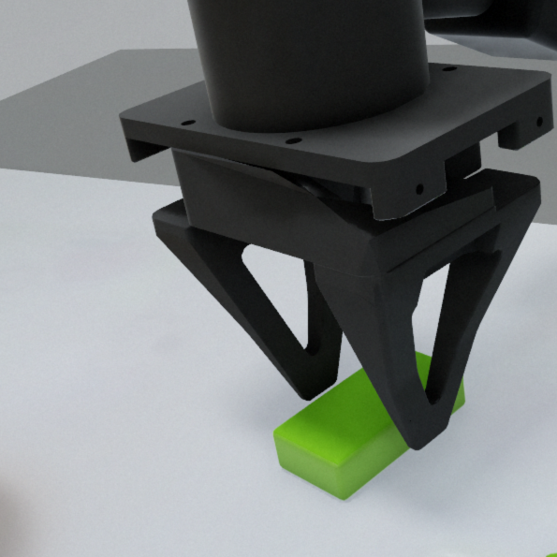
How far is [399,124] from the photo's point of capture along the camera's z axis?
0.207m

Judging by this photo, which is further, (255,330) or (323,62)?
(255,330)

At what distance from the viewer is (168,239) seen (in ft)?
0.863

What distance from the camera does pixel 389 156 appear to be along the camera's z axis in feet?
0.621

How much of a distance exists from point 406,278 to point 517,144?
0.139 feet

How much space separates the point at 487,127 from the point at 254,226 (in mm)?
61

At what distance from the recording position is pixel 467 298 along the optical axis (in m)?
0.250

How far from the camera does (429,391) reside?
26.1 cm

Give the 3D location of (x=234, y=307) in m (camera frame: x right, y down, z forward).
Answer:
(-0.013, 0.009, 0.270)

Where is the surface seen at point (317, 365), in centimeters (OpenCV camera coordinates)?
(1.3, 2.8, 29.5)

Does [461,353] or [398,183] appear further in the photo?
[461,353]

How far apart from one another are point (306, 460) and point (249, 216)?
80mm

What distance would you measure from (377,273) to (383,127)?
3.3 centimetres

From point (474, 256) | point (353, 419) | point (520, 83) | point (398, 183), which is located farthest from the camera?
point (353, 419)

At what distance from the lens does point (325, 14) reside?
203mm

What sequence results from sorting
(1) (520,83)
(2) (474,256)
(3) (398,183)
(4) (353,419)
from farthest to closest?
(4) (353,419) > (2) (474,256) > (1) (520,83) > (3) (398,183)

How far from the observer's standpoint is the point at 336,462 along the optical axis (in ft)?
0.846

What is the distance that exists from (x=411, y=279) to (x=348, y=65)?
0.051 metres

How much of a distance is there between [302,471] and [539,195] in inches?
4.16

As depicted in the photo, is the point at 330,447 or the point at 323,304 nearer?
the point at 330,447

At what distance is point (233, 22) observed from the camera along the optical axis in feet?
0.687

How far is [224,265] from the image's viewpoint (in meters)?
0.262

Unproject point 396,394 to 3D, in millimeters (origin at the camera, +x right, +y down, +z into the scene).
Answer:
(31, 31, 241)
